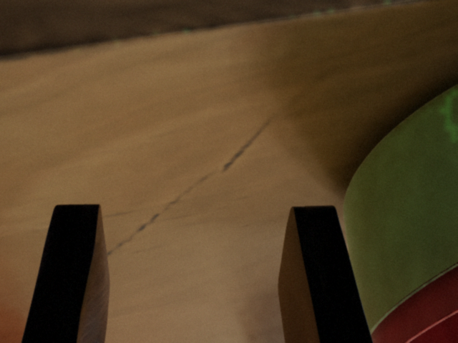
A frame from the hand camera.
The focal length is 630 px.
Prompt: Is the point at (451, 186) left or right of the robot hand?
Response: right

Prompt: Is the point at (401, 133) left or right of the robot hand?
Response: right

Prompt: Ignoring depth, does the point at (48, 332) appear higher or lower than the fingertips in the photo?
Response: Lower

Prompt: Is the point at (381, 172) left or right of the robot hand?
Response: right

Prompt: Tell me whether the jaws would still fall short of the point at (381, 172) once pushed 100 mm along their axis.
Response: No

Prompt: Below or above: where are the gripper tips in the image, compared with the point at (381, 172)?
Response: Below

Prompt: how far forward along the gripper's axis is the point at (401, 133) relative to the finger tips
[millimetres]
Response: 60

